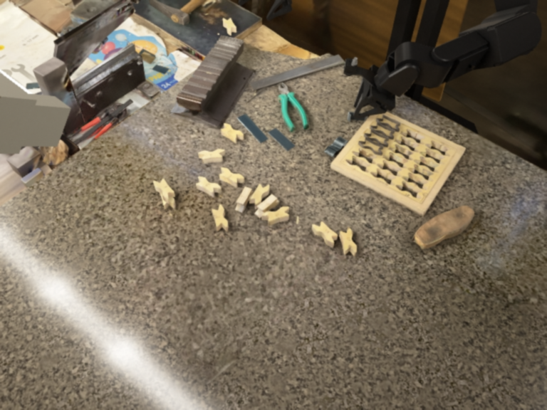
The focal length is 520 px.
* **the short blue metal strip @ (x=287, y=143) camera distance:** 46.9 in.
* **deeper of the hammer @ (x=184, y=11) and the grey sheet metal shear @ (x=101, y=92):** The hammer.
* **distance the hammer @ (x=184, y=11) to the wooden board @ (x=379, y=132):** 26.4 in.
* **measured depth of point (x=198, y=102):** 45.9 in.
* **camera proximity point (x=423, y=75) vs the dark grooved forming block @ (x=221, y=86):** Point (x=423, y=75).
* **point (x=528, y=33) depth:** 44.8 in.
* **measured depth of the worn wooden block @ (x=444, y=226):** 40.4 in.
